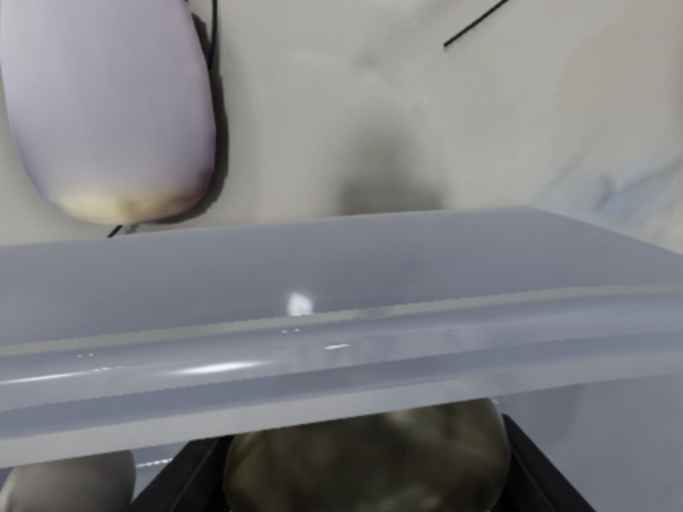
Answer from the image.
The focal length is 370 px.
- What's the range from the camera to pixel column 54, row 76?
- 0.072 metres
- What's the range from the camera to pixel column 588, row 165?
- 0.126 metres
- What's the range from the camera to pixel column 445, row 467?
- 0.069 metres
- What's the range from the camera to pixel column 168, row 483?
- 0.071 metres
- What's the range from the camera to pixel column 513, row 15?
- 0.103 metres
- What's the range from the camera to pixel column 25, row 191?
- 0.096 metres
